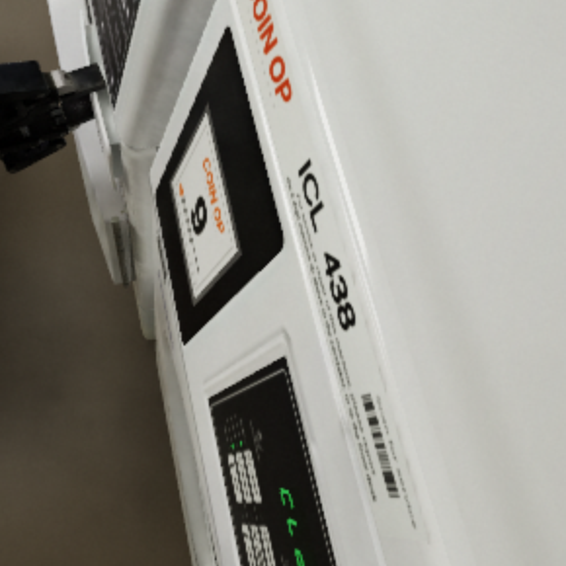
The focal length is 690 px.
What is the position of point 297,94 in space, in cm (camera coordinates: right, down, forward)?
(0.5, -6.9, 24.6)

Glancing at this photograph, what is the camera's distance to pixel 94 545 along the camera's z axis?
1.247 meters

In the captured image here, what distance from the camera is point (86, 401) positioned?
130.0 cm

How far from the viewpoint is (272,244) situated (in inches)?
11.36

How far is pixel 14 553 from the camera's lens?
1.220 meters

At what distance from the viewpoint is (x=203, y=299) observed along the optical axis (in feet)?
1.286

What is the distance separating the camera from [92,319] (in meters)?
1.338

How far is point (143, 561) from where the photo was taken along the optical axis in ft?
4.120

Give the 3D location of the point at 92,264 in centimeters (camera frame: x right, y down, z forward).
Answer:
(-38.7, -3.9, 136.3)

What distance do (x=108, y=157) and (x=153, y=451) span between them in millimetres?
892

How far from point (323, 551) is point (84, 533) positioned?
108.4 centimetres

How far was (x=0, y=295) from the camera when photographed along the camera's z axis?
1.317 metres

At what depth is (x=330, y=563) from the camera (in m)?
0.281

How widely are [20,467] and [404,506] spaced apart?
1182 mm

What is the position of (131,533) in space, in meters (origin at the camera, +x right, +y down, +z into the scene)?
(-0.273, 0.439, 1.262)
